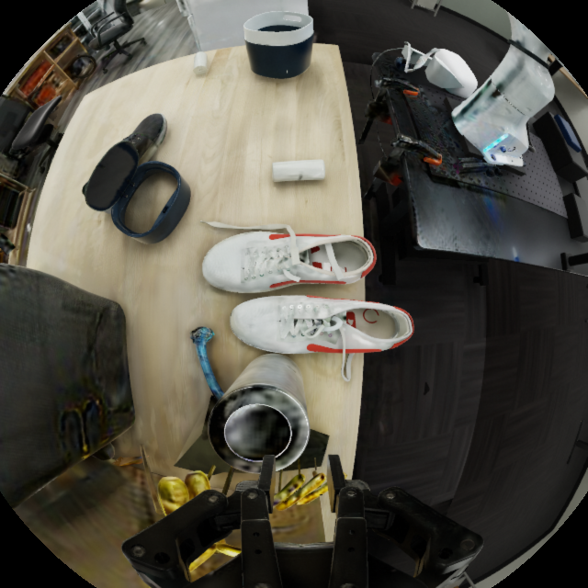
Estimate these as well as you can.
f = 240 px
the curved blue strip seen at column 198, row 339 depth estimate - 32.9 cm
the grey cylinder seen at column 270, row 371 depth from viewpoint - 24.0 cm
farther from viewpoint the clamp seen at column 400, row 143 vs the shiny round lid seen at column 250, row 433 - the clamp
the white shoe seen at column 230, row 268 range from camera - 31.7 cm
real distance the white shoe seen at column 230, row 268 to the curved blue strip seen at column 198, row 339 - 11.2 cm
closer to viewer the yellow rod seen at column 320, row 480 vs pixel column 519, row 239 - the yellow rod seen at column 320, row 480
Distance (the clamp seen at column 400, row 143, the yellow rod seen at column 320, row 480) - 54.1 cm
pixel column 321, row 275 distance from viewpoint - 29.3 cm
